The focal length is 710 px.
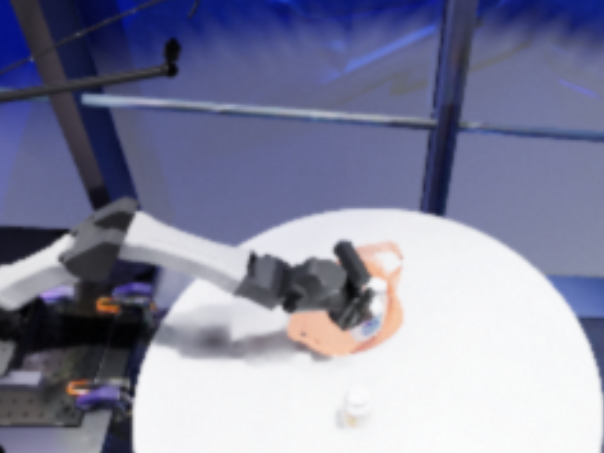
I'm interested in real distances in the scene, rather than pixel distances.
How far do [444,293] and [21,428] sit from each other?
31.89 inches

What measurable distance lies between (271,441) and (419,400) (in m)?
0.283

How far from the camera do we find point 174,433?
1.398 metres

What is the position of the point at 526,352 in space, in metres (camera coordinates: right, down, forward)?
(0.478, 0.272, 1.456)

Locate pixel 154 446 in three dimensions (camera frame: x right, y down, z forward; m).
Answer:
(-0.236, 0.392, 1.386)

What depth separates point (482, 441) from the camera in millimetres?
1339

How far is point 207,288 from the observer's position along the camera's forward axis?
1.596 metres

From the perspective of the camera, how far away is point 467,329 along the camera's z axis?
4.921 ft

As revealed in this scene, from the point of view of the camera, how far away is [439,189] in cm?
229.2

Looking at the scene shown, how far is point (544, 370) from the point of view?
4.679ft

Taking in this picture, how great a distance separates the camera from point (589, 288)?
9.137 ft

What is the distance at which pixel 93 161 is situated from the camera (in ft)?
7.706

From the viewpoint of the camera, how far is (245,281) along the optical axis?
1.224 metres

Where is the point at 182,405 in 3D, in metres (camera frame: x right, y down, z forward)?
(-0.197, 0.333, 1.432)

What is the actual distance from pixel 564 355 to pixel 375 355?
403 millimetres

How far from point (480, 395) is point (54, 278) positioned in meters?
0.777

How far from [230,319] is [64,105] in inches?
37.16
